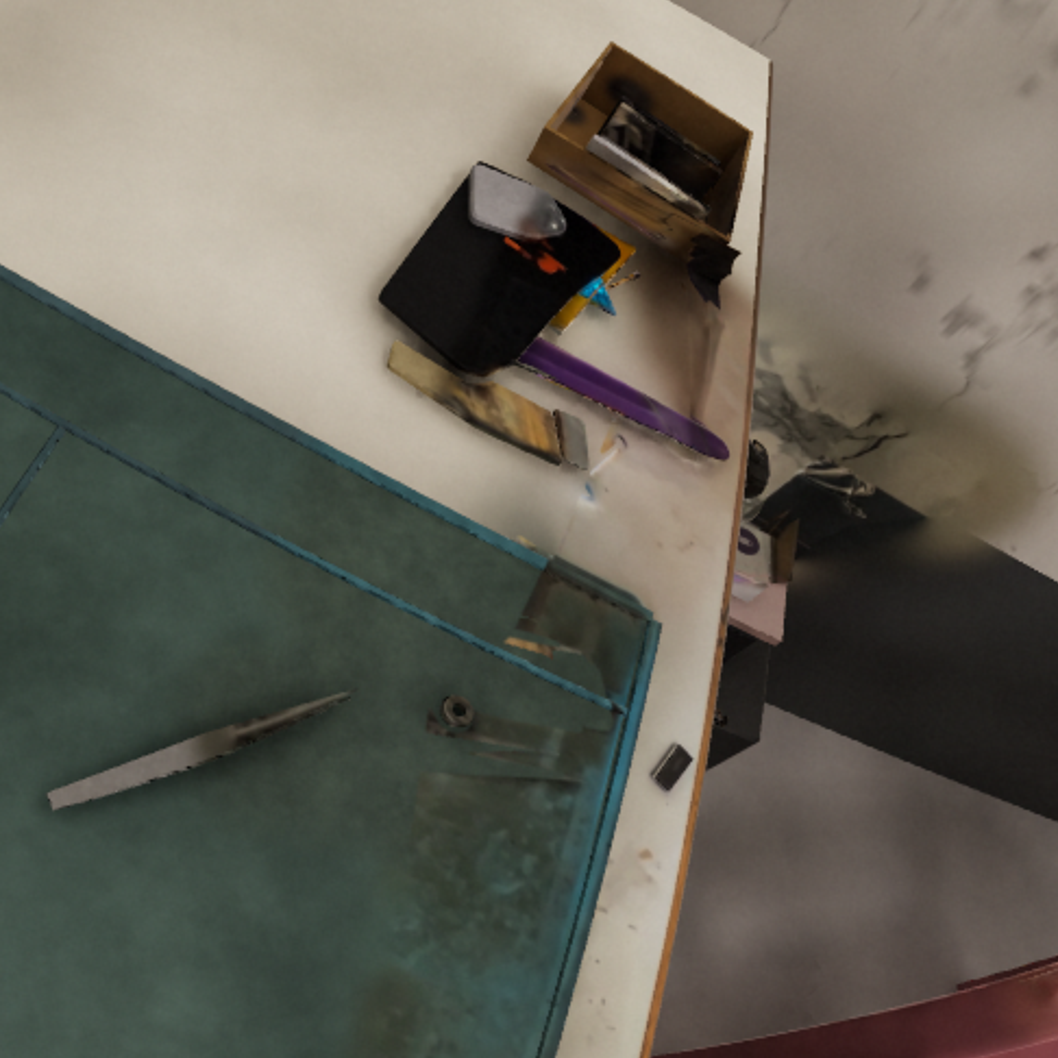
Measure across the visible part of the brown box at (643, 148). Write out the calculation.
Physical size ≈ 12.4 cm
Endpoints: (570, 91), (735, 221)
Size in pixels = √((735 - 570)² + (221 - 91)²) = 210 px
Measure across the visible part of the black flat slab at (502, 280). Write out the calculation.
Physical size ≈ 7.8 cm
Endpoints: (426, 230), (554, 315)
Size in pixels = √((554 - 426)² + (315 - 230)²) = 154 px
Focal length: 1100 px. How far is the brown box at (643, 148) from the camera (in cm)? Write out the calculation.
Distance = focal length × physical size / size in pixels = 1100 × 12.4 / 210 = 65.0 cm
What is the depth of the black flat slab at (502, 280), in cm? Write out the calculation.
Distance = focal length × physical size / size in pixels = 1100 × 7.8 / 154 = 55.7 cm
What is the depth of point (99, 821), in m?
0.329
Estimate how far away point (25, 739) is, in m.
0.335
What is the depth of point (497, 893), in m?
0.368
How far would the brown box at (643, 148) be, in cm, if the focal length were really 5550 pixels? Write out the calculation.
Distance = focal length × physical size / size in pixels = 5550 × 12.4 / 210 = 327.7 cm
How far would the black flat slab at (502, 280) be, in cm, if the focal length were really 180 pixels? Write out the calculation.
Distance = focal length × physical size / size in pixels = 180 × 7.8 / 154 = 9.1 cm
